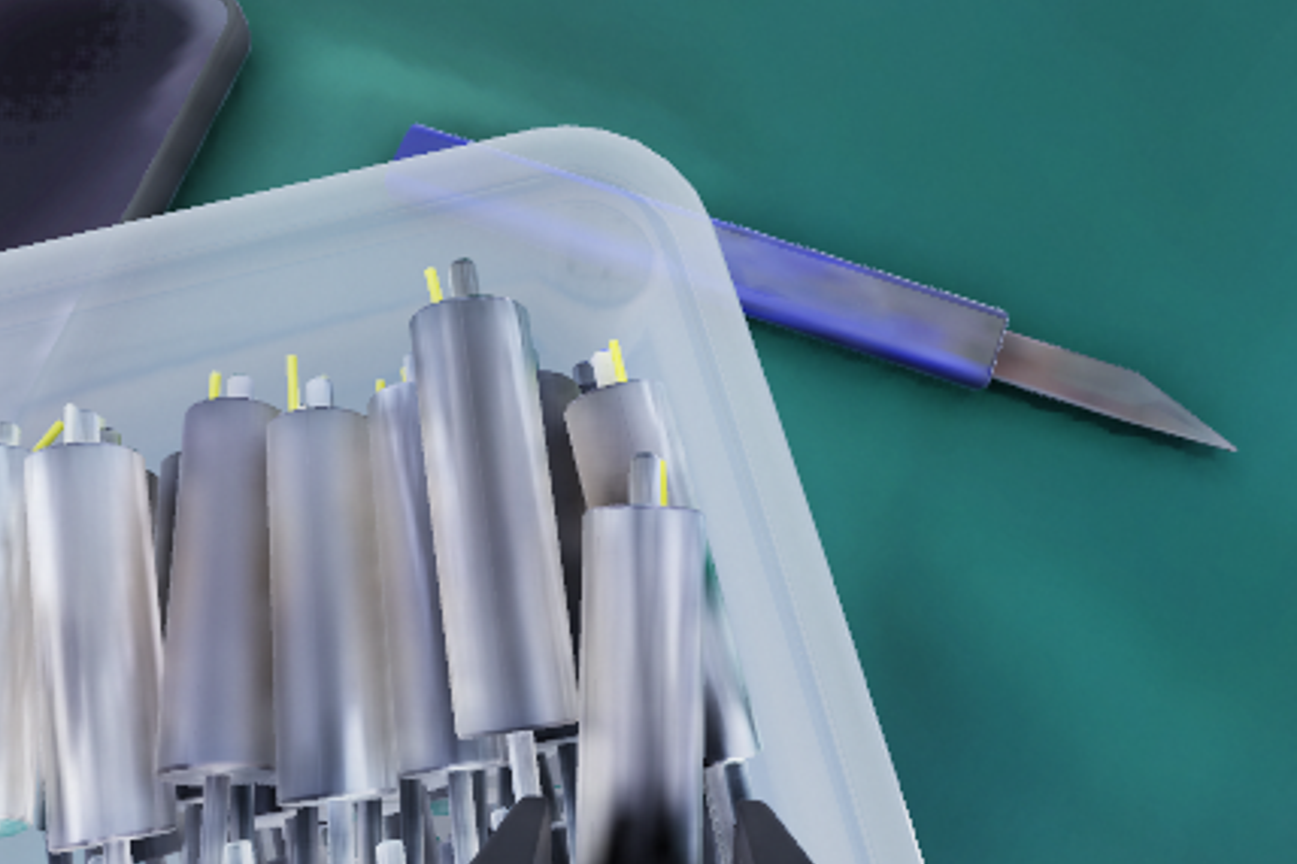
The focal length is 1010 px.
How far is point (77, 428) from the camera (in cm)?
13.5
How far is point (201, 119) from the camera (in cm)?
21.0
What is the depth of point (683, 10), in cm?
22.4
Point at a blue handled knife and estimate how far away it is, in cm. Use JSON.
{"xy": [753, 259], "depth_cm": 19.6}
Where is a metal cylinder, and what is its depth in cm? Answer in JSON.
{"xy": [650, 644], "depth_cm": 11.1}
